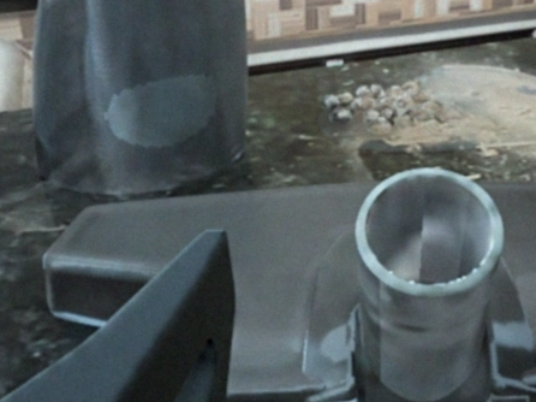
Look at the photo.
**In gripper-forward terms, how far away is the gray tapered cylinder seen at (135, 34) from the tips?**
21.1 cm

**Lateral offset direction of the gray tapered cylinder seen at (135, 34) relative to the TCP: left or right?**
left

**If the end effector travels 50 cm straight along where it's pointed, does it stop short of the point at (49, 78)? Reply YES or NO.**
NO

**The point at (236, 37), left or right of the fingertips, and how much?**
left by 7.2 cm

